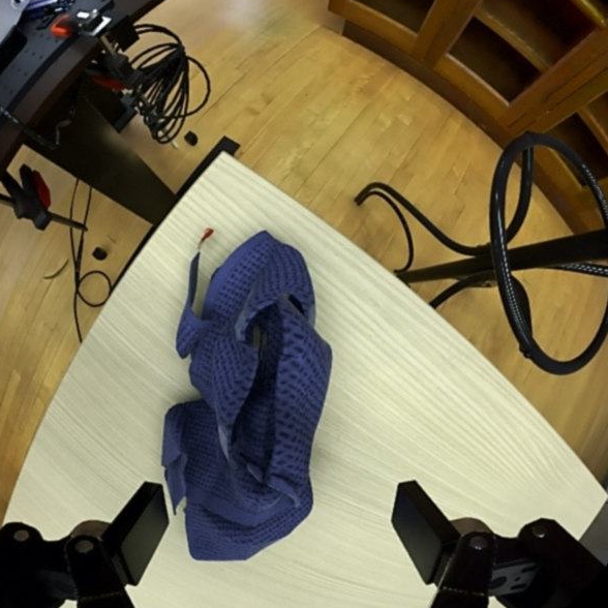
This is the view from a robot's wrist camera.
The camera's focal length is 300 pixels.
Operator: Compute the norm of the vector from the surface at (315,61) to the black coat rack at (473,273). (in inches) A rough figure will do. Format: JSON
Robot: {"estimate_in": 41}
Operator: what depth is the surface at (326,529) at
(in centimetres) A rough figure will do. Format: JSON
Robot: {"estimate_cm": 23}
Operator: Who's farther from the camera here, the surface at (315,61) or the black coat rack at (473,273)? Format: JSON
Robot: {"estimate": "surface at (315,61)"}
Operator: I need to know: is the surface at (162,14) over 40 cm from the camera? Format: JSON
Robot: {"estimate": true}
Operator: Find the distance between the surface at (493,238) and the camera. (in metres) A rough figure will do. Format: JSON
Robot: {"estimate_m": 0.27}
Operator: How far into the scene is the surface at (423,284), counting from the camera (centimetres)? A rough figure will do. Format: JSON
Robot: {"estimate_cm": 97}
